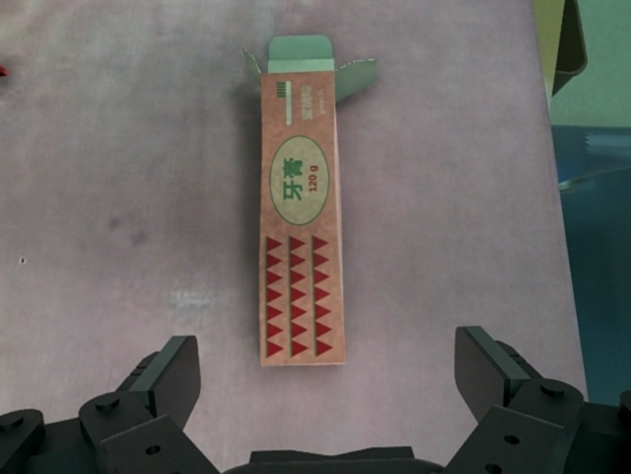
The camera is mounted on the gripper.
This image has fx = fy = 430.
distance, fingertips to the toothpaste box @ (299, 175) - 12.4 cm
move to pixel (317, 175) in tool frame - left: 0.3 cm; up: 5.6 cm; forward: 10.9 cm
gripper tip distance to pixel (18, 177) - 25.9 cm
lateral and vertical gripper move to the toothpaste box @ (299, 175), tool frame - left: 1.3 cm; up: 5.6 cm
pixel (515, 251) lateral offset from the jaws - right: 12.2 cm
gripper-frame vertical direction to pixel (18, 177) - up
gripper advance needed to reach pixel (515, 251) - 12.7 cm
